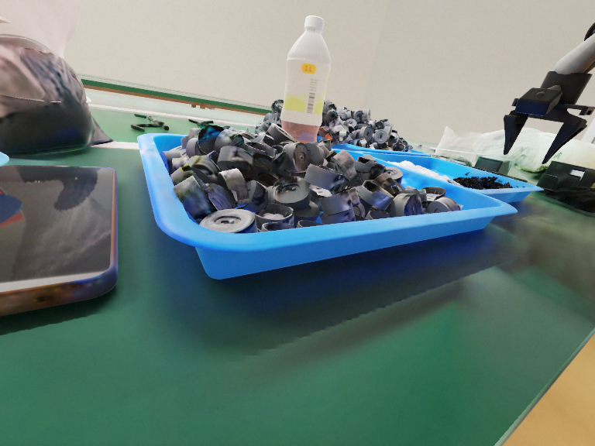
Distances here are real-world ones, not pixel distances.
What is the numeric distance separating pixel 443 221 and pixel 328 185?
0.085 m

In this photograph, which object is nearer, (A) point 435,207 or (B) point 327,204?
(B) point 327,204

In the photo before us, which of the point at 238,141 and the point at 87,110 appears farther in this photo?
the point at 87,110

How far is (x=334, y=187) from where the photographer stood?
181mm

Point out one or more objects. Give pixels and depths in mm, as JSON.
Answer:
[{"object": "bottle", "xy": [312, 56], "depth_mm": 444}, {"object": "blue tray", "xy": [314, 246], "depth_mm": 148}]

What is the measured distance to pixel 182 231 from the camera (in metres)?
0.109

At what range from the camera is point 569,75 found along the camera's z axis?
0.417 m

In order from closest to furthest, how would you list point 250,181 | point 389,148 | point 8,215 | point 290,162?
point 8,215, point 250,181, point 290,162, point 389,148

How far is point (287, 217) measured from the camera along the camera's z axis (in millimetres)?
170

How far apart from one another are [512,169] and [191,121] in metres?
0.863

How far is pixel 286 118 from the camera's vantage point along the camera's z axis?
0.495 m

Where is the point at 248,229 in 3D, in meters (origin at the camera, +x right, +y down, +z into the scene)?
(-0.024, 0.003, 0.126)

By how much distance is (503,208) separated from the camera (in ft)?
0.811

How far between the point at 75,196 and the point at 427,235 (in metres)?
0.256

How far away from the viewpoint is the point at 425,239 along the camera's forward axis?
0.730 feet

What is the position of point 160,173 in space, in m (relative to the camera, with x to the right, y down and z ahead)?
(-0.090, -0.033, 0.171)

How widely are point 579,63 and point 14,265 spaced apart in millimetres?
679

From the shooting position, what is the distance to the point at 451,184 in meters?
0.316
